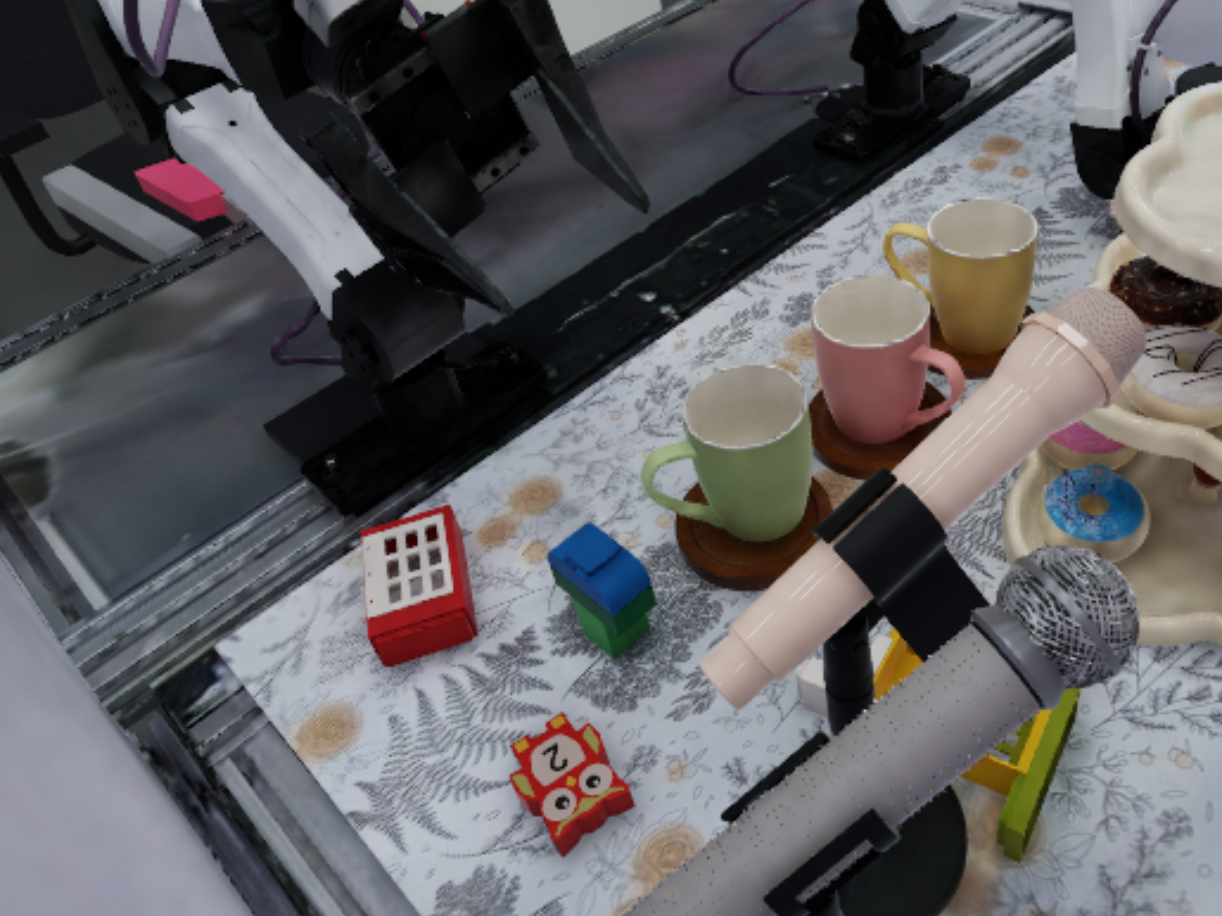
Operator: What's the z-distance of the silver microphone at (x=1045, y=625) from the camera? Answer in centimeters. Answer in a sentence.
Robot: The z-distance from the camera to the silver microphone at (x=1045, y=625) is 35.9 centimeters.
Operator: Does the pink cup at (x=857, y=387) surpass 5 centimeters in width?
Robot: yes
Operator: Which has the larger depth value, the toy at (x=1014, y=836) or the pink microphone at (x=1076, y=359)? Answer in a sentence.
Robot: Of the toy at (x=1014, y=836) and the pink microphone at (x=1076, y=359), the one with the larger depth is the toy.
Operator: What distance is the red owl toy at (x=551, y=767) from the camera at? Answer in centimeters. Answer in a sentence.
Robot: From the viewpoint of this photo, the red owl toy at (x=551, y=767) is 63.3 centimeters away.
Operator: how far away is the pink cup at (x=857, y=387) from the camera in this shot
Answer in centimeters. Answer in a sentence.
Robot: The pink cup at (x=857, y=387) appears at a camera distance of 76.6 centimeters.
